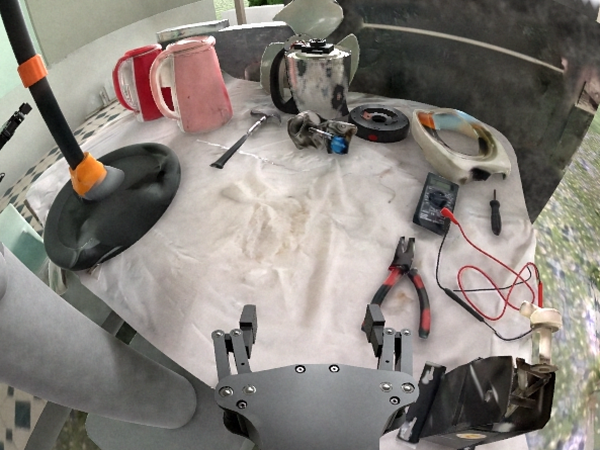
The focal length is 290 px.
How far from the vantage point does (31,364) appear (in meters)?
0.210

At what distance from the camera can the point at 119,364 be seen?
1.259 ft

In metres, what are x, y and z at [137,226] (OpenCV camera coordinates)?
(-0.318, 0.002, 0.500)

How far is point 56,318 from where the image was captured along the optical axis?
0.881ft

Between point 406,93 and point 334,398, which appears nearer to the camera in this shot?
point 334,398

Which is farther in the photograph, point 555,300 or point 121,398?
point 555,300

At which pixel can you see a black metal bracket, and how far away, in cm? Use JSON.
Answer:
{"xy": [500, 402], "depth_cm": 14.9}

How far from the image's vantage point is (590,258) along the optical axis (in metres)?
1.091

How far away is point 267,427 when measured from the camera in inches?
3.60

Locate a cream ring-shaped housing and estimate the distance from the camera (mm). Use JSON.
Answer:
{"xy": [458, 174], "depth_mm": 519}

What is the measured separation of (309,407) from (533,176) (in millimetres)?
1129

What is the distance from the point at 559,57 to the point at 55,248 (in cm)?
139.9

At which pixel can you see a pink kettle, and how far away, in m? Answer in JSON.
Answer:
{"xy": [211, 98], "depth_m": 0.674}

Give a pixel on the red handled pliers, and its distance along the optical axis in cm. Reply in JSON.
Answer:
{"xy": [404, 265], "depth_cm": 40.8}

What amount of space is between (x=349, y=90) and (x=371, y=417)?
44.05 inches

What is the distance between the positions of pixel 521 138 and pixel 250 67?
3.806ft

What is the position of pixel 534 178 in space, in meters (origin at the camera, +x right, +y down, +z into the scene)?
(0.862, -0.172, 0.800)

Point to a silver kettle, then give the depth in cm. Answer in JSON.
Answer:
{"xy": [324, 83], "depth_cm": 60.3}

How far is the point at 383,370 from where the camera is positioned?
0.118m

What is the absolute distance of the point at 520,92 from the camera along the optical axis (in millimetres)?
653

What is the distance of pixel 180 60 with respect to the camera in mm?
585

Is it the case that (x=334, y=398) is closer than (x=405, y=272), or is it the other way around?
(x=334, y=398)
